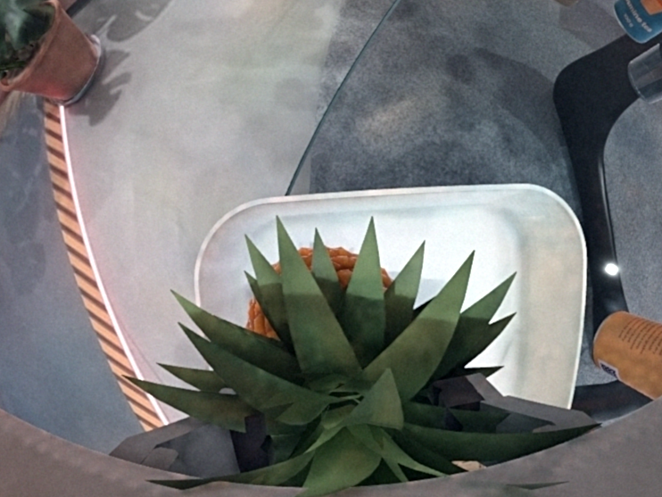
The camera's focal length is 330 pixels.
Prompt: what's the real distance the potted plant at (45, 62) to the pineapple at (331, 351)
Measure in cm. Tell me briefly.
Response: The distance is about 91.2 centimetres.

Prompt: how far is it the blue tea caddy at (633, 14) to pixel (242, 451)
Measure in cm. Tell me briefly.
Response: Roughly 50.8 centimetres in a straight line.

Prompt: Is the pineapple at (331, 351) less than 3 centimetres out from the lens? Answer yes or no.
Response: no

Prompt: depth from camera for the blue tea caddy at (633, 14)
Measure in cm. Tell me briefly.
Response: The blue tea caddy at (633, 14) sits about 19.0 centimetres away.

